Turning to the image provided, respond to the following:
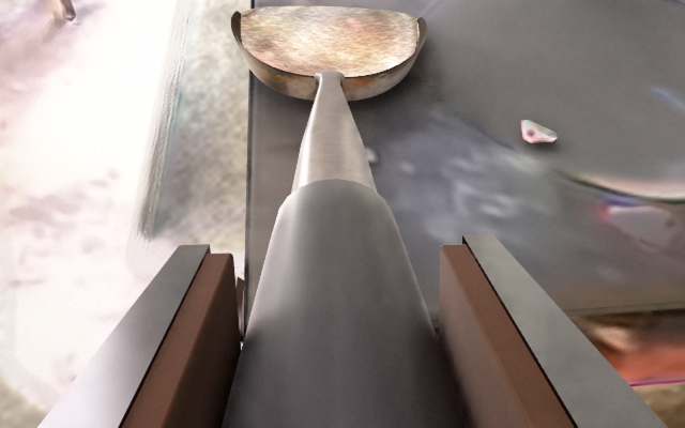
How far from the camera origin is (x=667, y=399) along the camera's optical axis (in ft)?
2.39

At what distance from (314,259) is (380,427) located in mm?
36

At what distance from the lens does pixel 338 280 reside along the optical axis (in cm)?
8.3

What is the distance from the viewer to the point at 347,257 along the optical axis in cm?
9.0

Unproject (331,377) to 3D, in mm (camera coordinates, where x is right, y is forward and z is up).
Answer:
(-1, 63, -15)

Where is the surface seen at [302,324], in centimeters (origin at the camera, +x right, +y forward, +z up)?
(-0.4, 7.3, -1.2)

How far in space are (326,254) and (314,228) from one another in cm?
1.1

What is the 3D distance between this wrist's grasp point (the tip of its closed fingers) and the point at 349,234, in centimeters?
1.7

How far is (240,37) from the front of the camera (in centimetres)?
35.3

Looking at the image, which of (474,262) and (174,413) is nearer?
(174,413)

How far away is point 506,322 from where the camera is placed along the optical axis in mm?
60

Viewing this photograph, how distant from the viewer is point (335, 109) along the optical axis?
0.680 feet

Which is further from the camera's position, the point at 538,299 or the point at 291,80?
the point at 291,80

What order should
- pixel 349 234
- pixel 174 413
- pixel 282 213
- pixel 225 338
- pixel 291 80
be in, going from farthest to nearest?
pixel 291 80, pixel 282 213, pixel 349 234, pixel 225 338, pixel 174 413

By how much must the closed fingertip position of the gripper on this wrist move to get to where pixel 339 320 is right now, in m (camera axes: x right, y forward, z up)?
(0.000, -0.010, -0.001)

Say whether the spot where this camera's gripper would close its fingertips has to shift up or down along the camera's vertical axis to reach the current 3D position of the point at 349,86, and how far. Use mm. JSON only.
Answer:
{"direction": "up", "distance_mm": 71}

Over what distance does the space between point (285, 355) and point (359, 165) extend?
3.33 inches

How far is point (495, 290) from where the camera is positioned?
66 mm

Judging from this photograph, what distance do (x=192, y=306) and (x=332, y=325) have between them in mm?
16

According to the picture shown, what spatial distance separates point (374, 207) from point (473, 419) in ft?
0.18

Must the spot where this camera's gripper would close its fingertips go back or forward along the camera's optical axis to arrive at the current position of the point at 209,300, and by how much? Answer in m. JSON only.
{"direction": "back", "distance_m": 0.016}

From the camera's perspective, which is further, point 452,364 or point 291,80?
point 291,80

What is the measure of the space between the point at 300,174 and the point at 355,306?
72mm

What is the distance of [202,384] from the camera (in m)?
0.06

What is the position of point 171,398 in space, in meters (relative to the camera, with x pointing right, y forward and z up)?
(-0.013, 0.050, -0.014)

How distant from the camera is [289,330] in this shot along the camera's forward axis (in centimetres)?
7.3

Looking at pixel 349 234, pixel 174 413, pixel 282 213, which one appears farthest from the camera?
pixel 282 213
